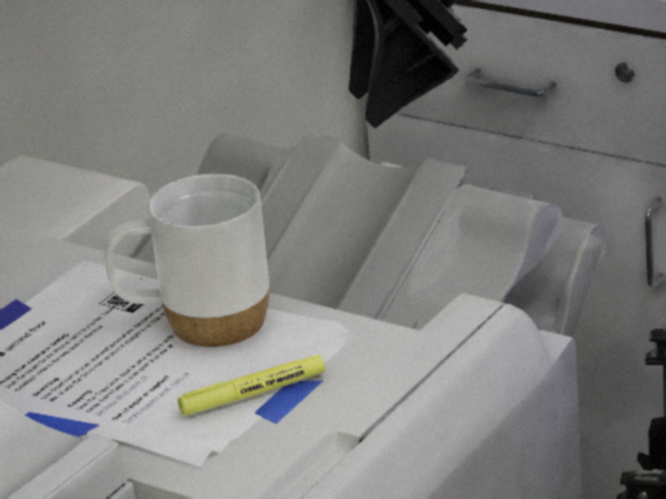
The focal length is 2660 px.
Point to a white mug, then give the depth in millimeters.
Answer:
(215, 296), 2075 millimeters

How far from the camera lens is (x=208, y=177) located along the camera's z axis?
2.119 m

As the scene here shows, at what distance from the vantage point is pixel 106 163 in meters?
2.880

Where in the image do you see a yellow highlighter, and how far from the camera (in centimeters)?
[249, 387], 202.7 centimeters

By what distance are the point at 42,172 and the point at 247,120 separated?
2.351 feet

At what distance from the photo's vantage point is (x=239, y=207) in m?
2.120

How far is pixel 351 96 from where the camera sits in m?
3.285

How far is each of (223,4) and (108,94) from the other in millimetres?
220

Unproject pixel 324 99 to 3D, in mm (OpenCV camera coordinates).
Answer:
(-10, -183, 3232)

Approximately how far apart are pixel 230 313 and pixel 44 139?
748mm

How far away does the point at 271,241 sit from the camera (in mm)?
2336

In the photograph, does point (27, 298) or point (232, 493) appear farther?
point (27, 298)

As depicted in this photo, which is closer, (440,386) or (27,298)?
(440,386)

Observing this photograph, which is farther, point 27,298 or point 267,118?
point 267,118

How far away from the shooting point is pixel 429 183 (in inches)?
91.46

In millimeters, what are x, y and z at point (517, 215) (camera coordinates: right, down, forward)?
(158, -30, 2274)

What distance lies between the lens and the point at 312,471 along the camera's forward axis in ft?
6.437

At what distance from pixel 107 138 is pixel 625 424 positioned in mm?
802

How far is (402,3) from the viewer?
1.932 m
